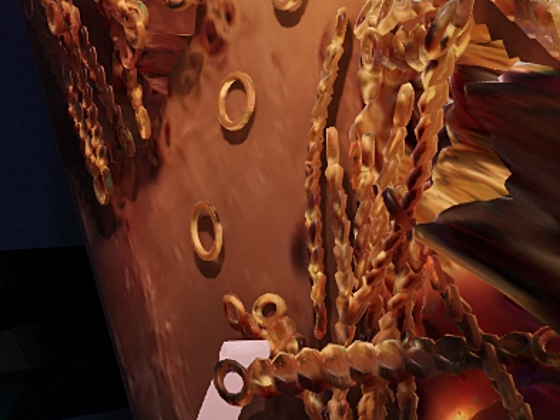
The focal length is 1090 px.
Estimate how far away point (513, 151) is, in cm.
31.2
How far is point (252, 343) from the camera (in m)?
0.482
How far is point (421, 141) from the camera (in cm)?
33.5
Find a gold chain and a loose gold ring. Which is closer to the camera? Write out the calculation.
Gold chain: pixel (348, 332), depth ≈ 44.7 cm
Loose gold ring: pixel (200, 208), depth ≈ 53.7 cm
Compare the depths: 44.7 < 53.7
Answer: gold chain
